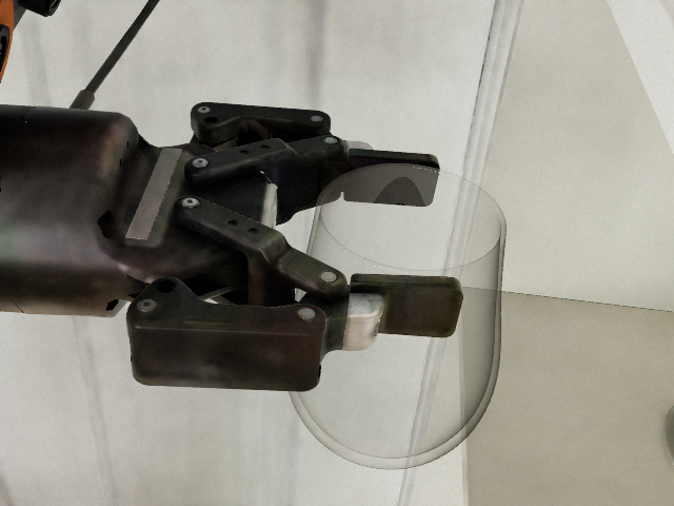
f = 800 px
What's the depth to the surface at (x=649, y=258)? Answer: About 447 mm.
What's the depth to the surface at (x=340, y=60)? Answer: About 581 mm.
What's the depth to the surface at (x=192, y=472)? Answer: About 894 mm.
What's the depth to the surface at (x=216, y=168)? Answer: About 295 mm.
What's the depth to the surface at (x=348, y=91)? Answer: About 596 mm.
